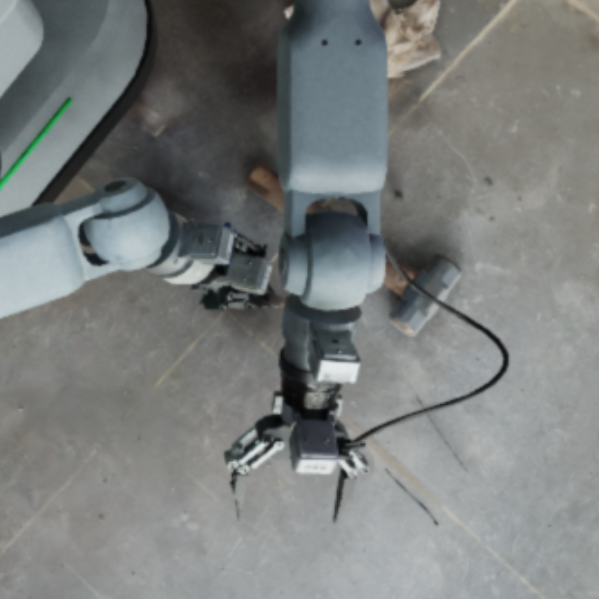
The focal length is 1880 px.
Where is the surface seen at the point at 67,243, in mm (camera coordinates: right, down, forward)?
(-260, -63, 2107)

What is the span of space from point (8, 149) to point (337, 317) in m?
0.661

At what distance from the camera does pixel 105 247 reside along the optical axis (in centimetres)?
211.8

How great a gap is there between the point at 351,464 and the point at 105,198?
0.441 metres

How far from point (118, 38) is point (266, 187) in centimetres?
28.1

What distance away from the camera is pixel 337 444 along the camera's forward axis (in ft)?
5.980

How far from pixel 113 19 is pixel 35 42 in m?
0.264

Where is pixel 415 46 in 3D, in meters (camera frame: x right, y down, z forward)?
(0.153, -0.336, 2.512)

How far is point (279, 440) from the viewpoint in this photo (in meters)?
1.856

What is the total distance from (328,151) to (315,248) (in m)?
0.091

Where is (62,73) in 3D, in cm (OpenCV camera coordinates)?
(-29.1, -27.7, 231.1)

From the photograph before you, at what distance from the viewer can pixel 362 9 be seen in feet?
5.772

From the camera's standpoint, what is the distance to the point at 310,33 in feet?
5.725

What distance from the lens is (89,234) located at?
2129 mm

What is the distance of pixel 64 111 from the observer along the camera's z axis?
7.668ft

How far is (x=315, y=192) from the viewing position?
1.770 metres

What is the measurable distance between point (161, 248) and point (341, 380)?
48.9 centimetres

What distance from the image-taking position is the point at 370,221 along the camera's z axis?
70.19 inches
